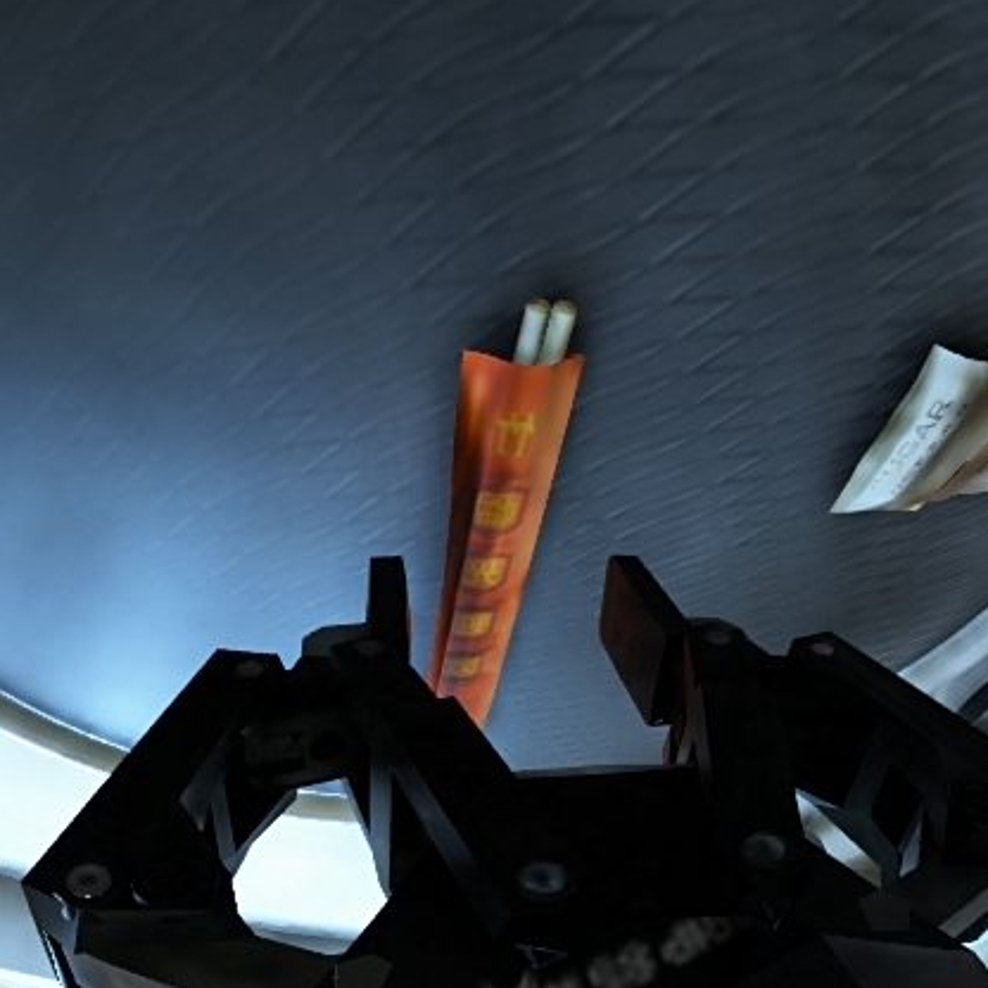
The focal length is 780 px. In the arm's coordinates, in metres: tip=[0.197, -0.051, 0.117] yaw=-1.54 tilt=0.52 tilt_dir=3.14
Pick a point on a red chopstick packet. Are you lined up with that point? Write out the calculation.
Red chopstick packet: pixel (514, 447)
Going straight down, the gripper lands at: (492, 516)
Offset right in the picture: about 0.002 m
Offset up in the picture: about 0.024 m
Picture right, in the arm's axes = (cos(yaw), sin(yaw)) = (cos(-1.54), sin(-1.54)) = (0.031, -1.000)
Picture up, in the arm's axes = (-sin(yaw), cos(yaw)) = (1.000, 0.031)
Move = offset right * picture right + offset up * picture up = 0.002 * (0.031, -1.000) + 0.024 * (1.000, 0.031) = (0.024, -0.001) m
Goal = tip + move = (0.197, -0.051) + (0.024, -0.001) = (0.221, -0.052) m
Length of the move = sqrt(0.024^2 + (-0.001)^2) = 0.024 m
Lined up (within 0.02 m)? 0.024 >= 0.02, so no
